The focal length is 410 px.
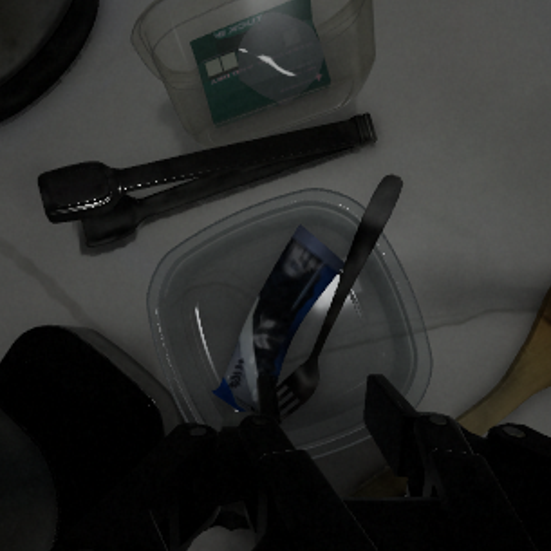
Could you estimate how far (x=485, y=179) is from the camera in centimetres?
32.4

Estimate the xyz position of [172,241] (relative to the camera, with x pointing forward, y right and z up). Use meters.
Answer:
(0.333, -0.086, 0.026)

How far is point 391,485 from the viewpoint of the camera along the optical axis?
287 millimetres

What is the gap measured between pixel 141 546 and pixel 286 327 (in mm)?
237

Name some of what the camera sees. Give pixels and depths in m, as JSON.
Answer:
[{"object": "clear container", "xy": [259, 31], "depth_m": 0.245}, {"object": "silver utensil", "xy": [87, 199], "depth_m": 0.267}, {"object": "steel fork", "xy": [387, 196], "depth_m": 0.263}, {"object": "snack bar", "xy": [288, 295], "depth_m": 0.303}]

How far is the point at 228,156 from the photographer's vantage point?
11.68 inches

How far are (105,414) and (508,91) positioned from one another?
366 mm

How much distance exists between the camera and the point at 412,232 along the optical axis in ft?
1.056

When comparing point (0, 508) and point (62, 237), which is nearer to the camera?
point (0, 508)

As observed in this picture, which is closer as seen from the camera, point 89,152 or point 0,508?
point 0,508

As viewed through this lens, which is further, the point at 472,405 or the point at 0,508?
the point at 472,405

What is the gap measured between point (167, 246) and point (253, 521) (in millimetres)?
258

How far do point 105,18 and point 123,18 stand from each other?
0.017 m

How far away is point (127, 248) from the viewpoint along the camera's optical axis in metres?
0.334

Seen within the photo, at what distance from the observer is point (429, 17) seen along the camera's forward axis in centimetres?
34.5

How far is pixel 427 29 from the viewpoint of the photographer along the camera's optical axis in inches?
13.54

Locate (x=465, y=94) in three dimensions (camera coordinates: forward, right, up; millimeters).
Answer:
(335, 133, 127)

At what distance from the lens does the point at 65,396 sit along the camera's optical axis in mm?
270
